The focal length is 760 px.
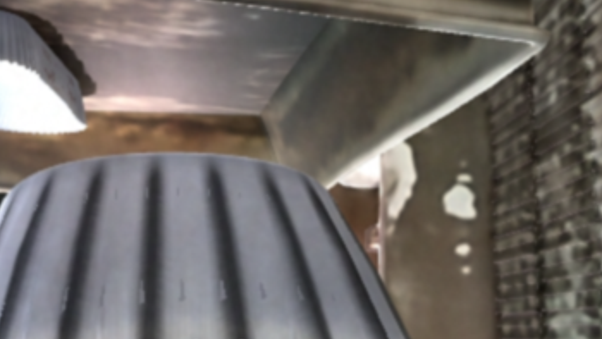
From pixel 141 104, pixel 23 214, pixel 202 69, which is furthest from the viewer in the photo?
pixel 141 104

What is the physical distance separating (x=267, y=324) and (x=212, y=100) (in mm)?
413

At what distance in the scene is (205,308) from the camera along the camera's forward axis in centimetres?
7.9

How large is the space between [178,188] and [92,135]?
0.435m

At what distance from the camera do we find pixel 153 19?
1.123 feet

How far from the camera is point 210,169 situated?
0.093 meters

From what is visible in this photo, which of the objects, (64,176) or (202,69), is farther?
(202,69)

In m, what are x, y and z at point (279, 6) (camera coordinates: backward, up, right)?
(-0.169, 0.037, -0.005)

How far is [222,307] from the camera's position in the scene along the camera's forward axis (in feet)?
0.263

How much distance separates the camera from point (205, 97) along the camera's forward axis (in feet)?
1.563

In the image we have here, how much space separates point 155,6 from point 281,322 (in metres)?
0.268

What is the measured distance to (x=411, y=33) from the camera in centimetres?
26.8

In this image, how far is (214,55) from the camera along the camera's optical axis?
0.396 m

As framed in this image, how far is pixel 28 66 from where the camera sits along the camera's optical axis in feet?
1.062

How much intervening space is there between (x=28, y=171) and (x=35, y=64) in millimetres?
186

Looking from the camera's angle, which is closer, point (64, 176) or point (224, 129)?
point (64, 176)

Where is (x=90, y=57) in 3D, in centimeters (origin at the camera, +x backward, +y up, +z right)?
(-39.4, 6.0, -11.3)
